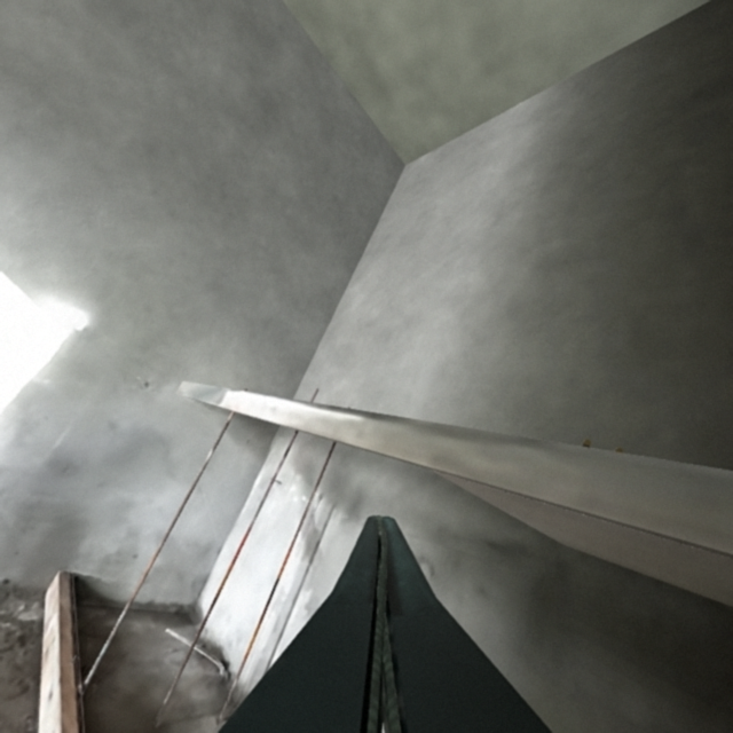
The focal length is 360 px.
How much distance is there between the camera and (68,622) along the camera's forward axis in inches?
42.48

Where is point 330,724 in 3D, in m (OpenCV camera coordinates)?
(-0.004, 0.036, 0.035)

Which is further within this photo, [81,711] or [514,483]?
[81,711]

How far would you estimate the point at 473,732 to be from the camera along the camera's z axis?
3.5 cm

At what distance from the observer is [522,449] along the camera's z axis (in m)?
0.406

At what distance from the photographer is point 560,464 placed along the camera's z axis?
14.64 inches

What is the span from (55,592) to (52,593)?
4.0 centimetres

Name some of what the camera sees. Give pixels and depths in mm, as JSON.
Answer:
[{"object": "long straight board", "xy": [635, 527], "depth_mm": 310}]

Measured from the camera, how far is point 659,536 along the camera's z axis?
306 mm

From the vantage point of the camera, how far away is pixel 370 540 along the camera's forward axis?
77mm

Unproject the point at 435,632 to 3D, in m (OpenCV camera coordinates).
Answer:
(0.009, 0.036, 0.049)

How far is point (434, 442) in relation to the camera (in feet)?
1.622

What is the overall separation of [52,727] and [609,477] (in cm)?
124.0

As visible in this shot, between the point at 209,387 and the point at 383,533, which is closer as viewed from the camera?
the point at 383,533

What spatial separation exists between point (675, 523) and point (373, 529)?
0.339 m

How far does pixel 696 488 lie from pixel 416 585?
1.172 feet

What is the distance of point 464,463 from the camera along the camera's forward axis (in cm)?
44.8

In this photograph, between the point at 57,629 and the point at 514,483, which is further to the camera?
the point at 57,629
